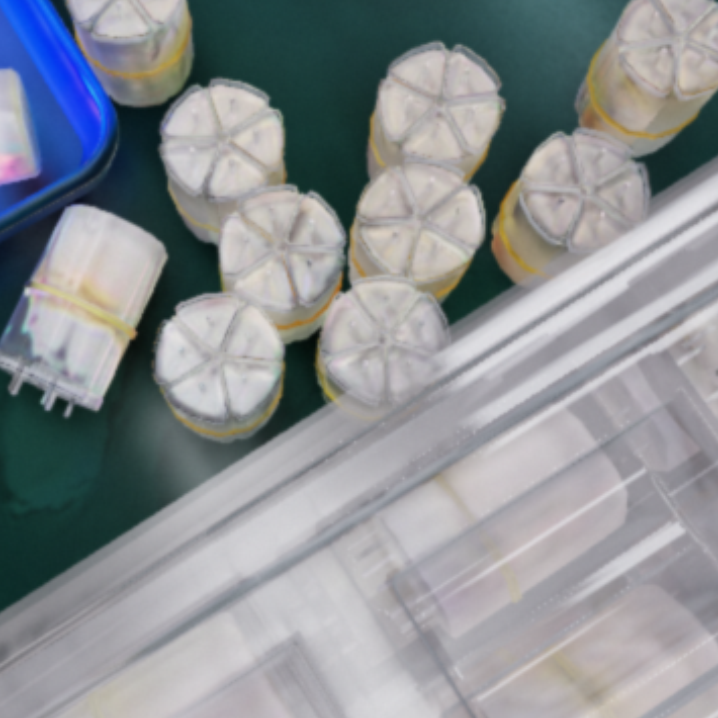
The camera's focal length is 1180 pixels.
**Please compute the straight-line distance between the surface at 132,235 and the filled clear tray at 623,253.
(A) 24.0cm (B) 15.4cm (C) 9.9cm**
B

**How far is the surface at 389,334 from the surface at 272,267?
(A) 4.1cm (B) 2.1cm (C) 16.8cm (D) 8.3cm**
A

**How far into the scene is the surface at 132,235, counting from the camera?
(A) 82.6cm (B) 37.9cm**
B

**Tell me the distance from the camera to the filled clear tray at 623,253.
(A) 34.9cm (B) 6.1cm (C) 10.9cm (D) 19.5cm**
A

